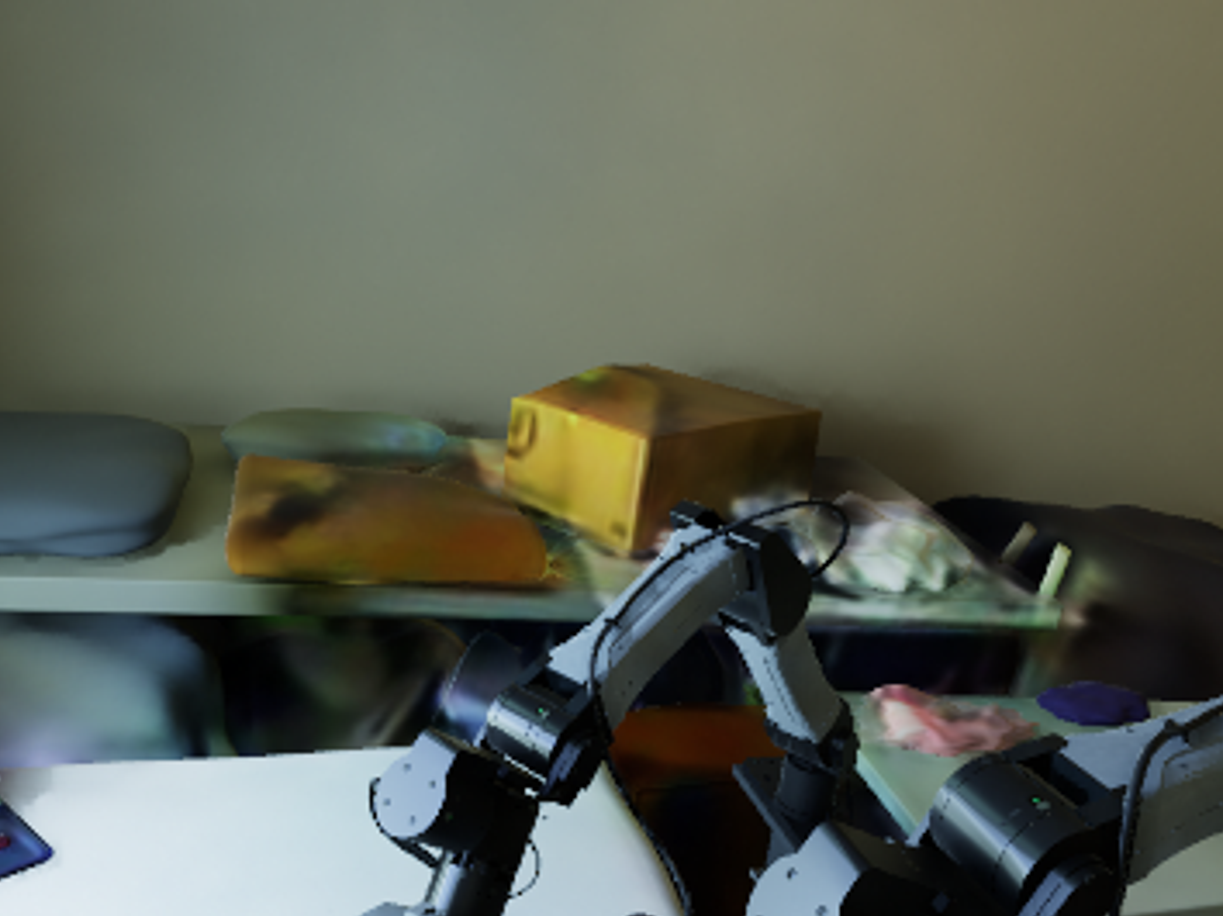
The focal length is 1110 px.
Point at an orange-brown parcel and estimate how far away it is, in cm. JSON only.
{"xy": [343, 527], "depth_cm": 172.8}
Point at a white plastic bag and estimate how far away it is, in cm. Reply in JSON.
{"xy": [865, 561], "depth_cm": 191.4}
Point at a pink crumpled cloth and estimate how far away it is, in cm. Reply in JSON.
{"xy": [906, 706], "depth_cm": 161.4}
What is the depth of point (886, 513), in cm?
203.6
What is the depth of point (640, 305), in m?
2.440
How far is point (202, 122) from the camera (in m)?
2.112
